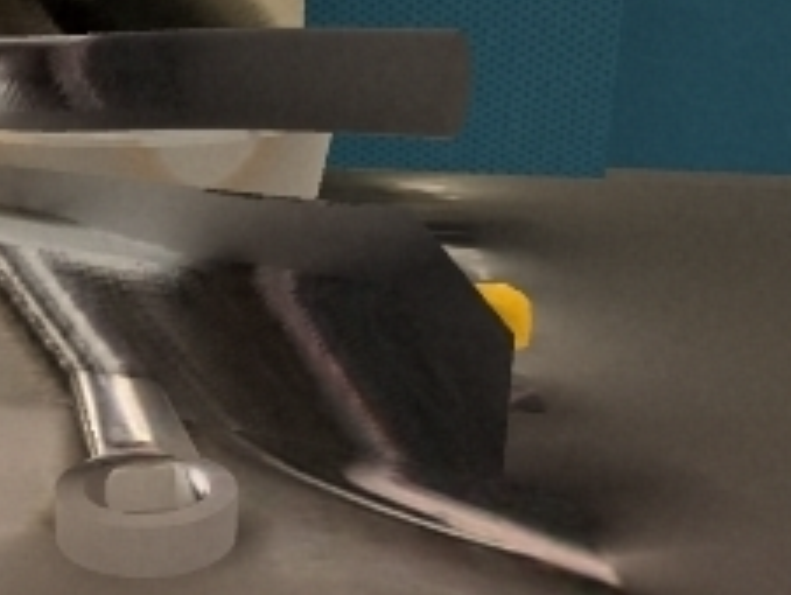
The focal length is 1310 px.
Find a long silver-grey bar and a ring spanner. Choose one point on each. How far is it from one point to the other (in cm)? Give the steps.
Long silver-grey bar: pixel (173, 75), depth ≈ 31.1 cm
Ring spanner: pixel (148, 477), depth ≈ 29.8 cm
Difference in the image plane ≈ 9.4 cm
Depth difference = 31.1 - 29.8 = 1.3 cm
Distance = √(difference in the image plane² + depth difference²) = √(9.4² + 1.3²) = 9.5 cm
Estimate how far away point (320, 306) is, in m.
0.326
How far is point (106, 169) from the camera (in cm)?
39.6
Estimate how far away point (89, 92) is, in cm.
32.2
